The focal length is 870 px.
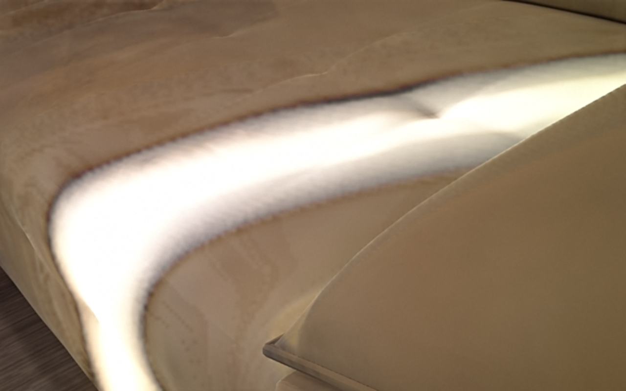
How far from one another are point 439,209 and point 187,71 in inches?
23.32

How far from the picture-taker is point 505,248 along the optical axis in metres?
0.426

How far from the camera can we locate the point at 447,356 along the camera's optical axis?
0.410 meters

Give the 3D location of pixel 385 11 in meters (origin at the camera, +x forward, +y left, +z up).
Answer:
(1.112, -0.092, 0.234)

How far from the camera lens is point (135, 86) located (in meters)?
1.021

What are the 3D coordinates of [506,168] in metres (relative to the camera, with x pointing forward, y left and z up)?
(0.510, -0.113, 0.016)

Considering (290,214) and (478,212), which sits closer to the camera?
(478,212)

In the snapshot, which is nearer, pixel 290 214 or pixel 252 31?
pixel 290 214

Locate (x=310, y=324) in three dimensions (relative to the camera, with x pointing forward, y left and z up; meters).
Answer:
(0.528, 0.001, -0.078)

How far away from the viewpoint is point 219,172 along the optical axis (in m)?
0.798

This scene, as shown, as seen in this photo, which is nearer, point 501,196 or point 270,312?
point 501,196

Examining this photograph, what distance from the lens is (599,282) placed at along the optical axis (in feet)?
1.257

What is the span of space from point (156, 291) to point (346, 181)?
0.597ft

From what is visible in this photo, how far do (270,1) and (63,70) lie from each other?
294 mm

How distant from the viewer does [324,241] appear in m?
0.663

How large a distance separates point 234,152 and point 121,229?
12.7 cm

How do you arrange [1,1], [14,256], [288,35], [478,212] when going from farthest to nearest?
[1,1] > [14,256] > [288,35] > [478,212]

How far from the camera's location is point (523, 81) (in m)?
0.848

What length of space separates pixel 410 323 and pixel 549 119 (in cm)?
38.6

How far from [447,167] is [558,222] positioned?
0.972 ft

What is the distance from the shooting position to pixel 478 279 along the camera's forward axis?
0.422 m

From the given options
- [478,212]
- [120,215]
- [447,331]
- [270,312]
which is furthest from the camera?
[120,215]

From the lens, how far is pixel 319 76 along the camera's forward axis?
0.955 m
